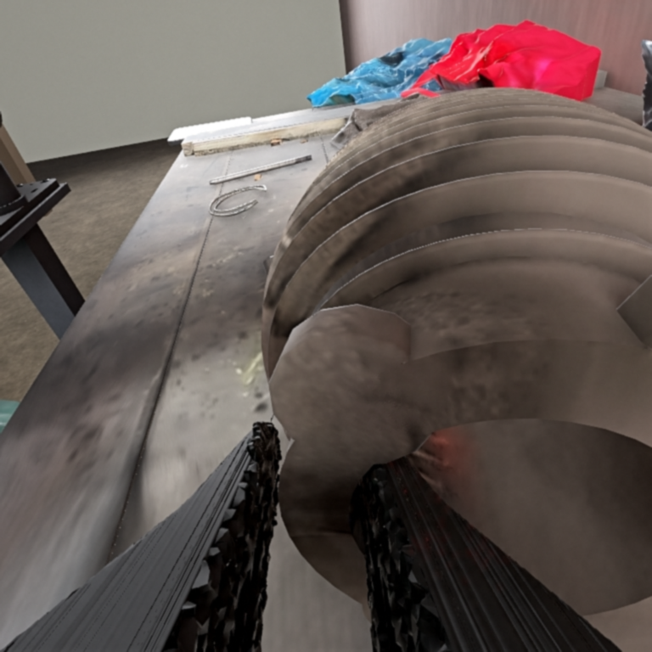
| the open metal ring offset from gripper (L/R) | left by 9.4 cm |
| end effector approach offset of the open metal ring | 42.0 cm |
